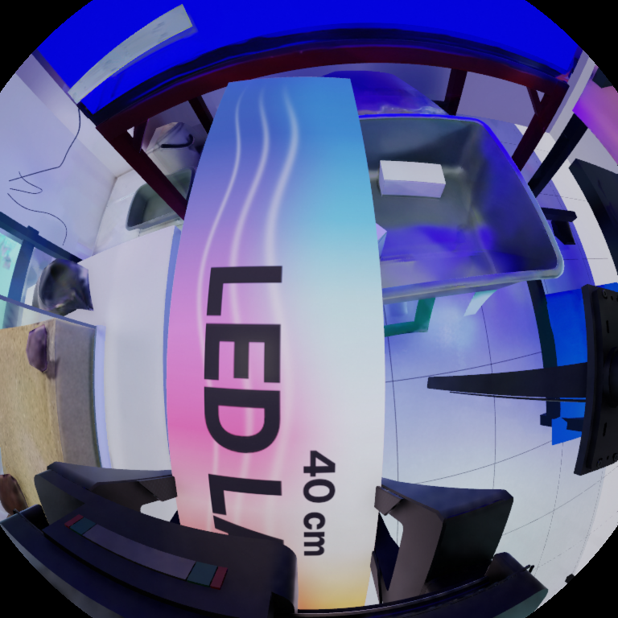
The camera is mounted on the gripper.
The green plastic stool at (422, 314) has a depth from the camera of 79 centimetres.
The camera is separated from the small white box at (399, 183) by 49 centimetres.
Along the camera's viewing axis, the spot at (326, 209) is 9 centimetres out.
The camera's distance to the spot at (240, 232) comes out to 9 centimetres.
